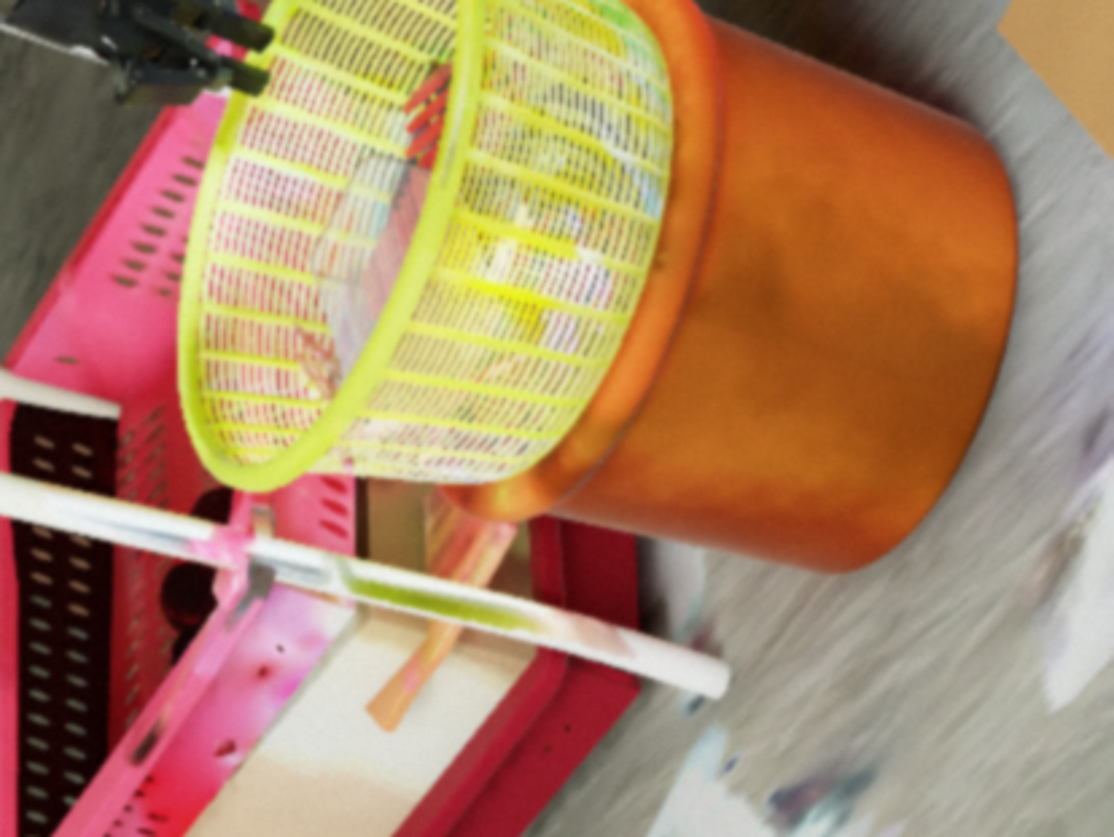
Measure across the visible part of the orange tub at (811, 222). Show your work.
Actual size ~ 32.6 cm
Edges: (673, 543), (851, 75)
Apparent size = sqrt((851 - 673)**2 + (543 - 75)**2) = 501 px
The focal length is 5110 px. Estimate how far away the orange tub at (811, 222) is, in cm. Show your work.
Distance = focal length * actual size / apparent size = 5110 * 32.6 / 501 = 332.5 cm
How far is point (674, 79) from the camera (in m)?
3.234
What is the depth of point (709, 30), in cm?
329.4
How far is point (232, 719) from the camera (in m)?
3.572
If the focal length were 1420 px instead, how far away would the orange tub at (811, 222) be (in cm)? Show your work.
Distance = focal length * actual size / apparent size = 1420 * 32.6 / 501 = 92.4 cm
